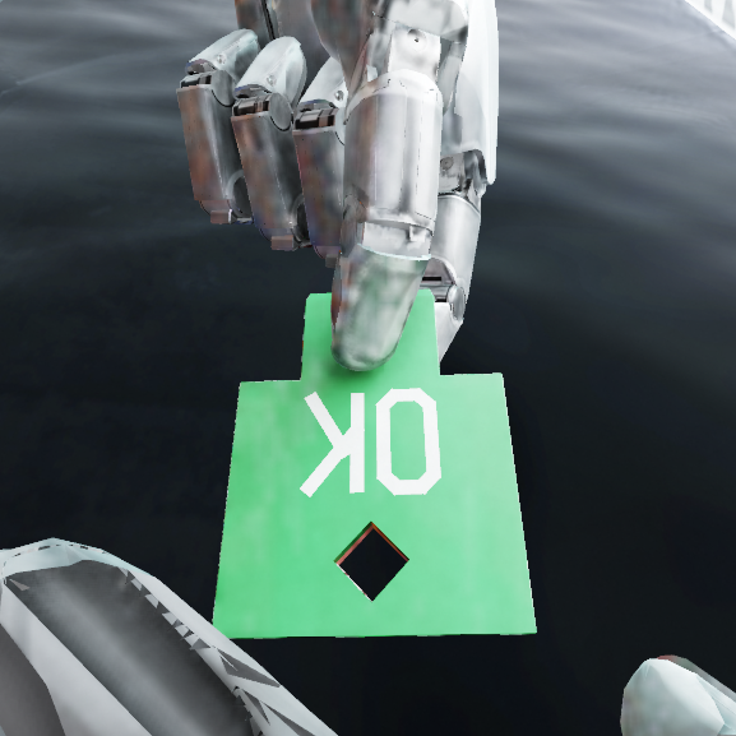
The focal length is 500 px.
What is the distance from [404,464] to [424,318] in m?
0.039

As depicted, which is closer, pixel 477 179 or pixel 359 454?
pixel 359 454

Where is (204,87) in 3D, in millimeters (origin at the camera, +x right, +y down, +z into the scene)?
(-49, -84, 152)

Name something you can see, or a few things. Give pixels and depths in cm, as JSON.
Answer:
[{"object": "tag", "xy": [394, 459], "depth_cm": 11.3}]

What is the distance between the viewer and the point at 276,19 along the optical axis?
0.167 meters

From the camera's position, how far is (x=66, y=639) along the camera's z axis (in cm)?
1.7

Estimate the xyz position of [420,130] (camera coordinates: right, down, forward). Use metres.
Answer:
(0.011, -0.047, 0.100)

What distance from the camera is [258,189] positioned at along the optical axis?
0.157m

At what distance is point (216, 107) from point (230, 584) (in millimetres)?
135

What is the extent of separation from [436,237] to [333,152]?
0.046 m

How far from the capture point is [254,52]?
0.165 m

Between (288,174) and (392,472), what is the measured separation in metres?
0.098

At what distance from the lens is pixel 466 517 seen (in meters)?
0.106

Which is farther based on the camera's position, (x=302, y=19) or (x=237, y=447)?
(x=302, y=19)

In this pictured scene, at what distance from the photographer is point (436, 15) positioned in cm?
10.1

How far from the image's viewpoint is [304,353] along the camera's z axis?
0.126m

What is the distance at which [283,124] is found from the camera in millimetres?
151

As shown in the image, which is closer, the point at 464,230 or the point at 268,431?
the point at 268,431
